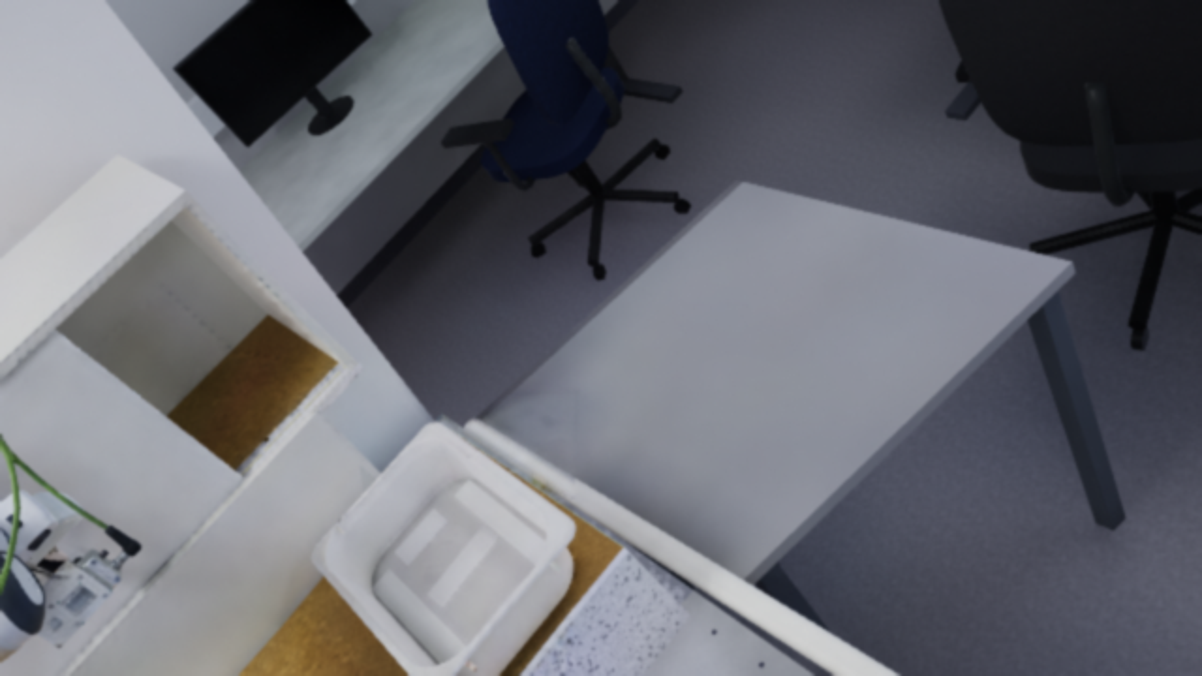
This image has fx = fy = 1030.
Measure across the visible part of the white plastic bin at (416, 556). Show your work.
True size ≈ 29.4 cm
Edges: (379, 641), (521, 482)
Size in pixels = sqrt((521 - 379)^2 + (641 - 482)^2) = 213 px
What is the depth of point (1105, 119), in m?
1.971
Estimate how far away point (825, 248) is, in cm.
192.9
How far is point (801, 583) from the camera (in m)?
2.434
